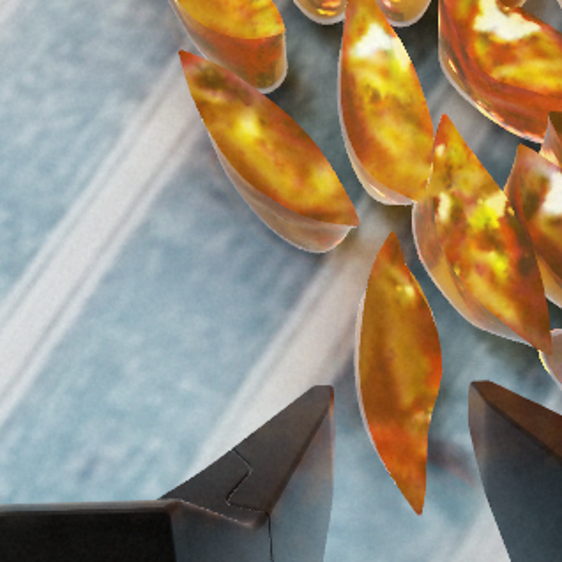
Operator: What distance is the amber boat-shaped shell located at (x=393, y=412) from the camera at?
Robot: 5 in
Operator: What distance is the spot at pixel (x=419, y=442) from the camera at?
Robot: 5 in
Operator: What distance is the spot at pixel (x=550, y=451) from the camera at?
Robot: 3 in
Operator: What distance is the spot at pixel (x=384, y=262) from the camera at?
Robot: 5 in
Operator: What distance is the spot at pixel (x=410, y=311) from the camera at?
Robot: 5 in
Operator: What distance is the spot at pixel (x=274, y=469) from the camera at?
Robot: 3 in
